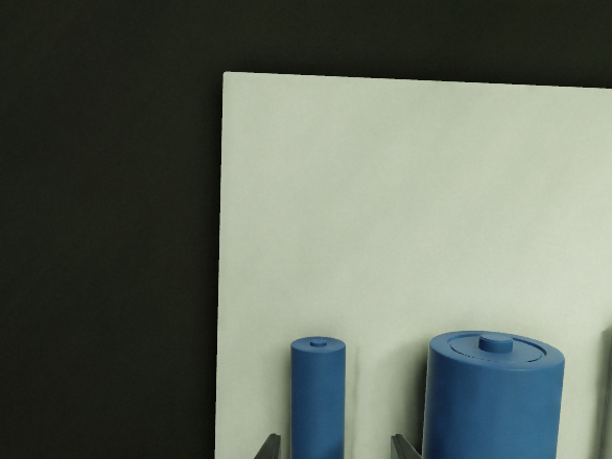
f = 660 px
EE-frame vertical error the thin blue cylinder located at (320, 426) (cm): up: 0.5
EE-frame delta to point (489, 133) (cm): right: 4.1, up: 8.1, forward: 2.1
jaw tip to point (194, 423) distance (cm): 5.1
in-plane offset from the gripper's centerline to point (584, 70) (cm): right: 6.9, up: 9.8
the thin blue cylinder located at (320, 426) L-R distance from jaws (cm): left: 0.4
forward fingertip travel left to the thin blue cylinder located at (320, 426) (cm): 1.0
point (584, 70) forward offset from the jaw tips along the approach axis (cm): 2.7
